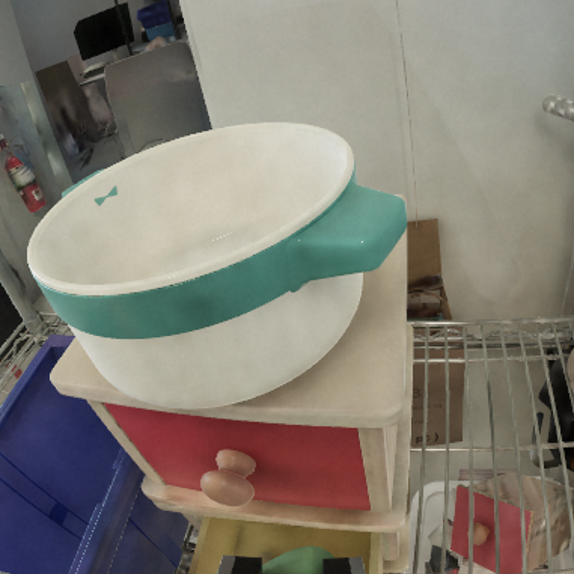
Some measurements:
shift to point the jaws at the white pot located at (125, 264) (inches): left 3.3, up 4.7
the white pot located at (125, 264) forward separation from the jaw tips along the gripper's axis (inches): 2.4
